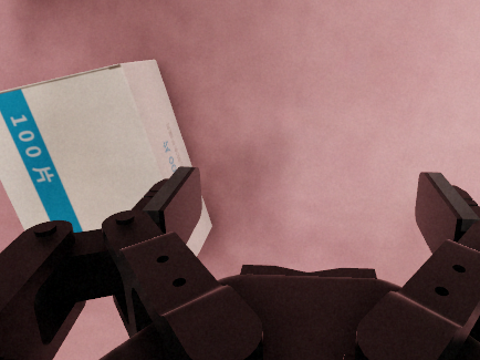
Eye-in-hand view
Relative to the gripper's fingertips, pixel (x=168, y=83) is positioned 9.3 cm to the left, 2.3 cm up and 10.4 cm forward.
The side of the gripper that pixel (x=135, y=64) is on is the left.
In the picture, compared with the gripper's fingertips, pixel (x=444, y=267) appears lower.
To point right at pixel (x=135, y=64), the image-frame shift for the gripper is up.
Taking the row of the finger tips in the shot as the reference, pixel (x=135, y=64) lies above it.
